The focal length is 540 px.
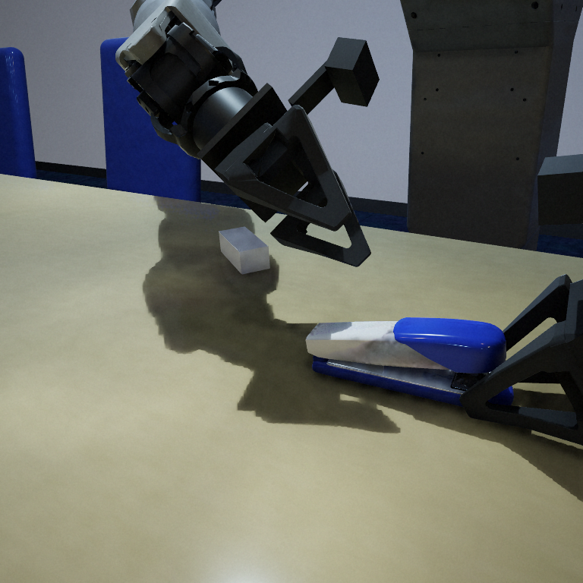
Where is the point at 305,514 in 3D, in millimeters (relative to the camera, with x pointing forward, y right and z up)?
(261, 7, -108)

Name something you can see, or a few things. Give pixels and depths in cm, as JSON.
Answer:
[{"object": "white box", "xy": [231, 241], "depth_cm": 55.5}]

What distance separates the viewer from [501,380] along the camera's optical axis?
0.293 meters

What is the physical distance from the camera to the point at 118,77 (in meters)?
1.613

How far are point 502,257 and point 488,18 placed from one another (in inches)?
13.02

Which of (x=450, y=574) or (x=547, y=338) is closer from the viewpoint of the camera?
(x=450, y=574)

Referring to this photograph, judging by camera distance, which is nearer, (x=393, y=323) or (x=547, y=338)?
(x=547, y=338)

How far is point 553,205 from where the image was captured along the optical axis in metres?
0.251

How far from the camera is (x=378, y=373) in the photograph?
0.345 meters

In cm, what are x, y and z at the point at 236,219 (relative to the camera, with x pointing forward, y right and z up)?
(71.1, -7.3, 9.5)

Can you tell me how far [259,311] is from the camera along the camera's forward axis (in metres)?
0.462

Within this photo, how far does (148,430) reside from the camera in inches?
12.79

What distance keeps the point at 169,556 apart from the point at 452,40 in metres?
0.708

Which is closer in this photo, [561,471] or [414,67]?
[561,471]

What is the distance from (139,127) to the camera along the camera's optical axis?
159.1cm

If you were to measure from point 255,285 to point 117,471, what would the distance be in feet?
0.814

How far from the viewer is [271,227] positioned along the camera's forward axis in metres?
0.673

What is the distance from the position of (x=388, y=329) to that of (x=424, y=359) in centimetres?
3.0
